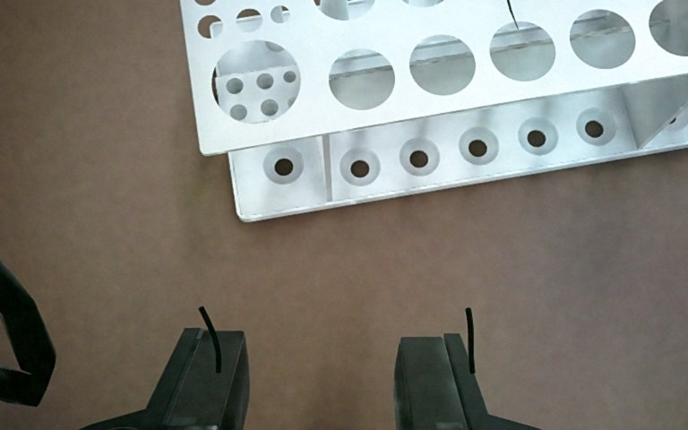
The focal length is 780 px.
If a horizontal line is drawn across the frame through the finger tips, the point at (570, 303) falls above it.
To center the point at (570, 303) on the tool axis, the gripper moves 11 cm to the right and 4 cm down.
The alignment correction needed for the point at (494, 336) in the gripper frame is 7 cm to the right and 5 cm down.
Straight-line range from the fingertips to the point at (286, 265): 15 cm.
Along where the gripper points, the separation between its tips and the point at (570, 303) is 14 cm.
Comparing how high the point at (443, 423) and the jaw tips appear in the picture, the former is lower.
